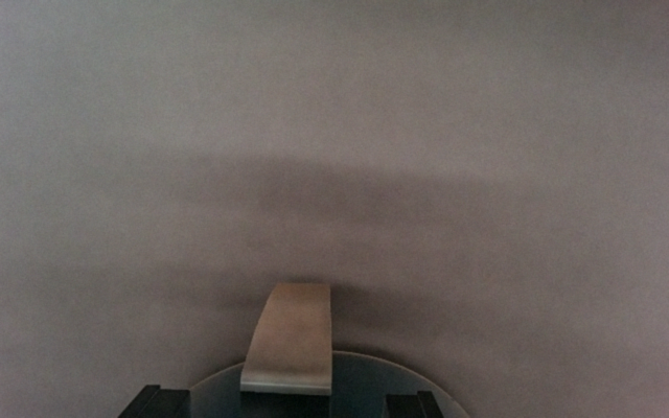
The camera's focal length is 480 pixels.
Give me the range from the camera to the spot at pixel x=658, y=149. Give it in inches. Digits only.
12.4

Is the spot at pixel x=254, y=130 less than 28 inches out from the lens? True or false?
True

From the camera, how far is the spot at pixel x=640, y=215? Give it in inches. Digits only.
12.6

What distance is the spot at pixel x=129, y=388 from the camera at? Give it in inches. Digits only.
12.9

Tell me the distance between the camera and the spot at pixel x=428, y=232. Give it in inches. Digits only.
12.6

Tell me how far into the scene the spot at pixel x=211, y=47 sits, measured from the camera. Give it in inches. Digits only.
12.2

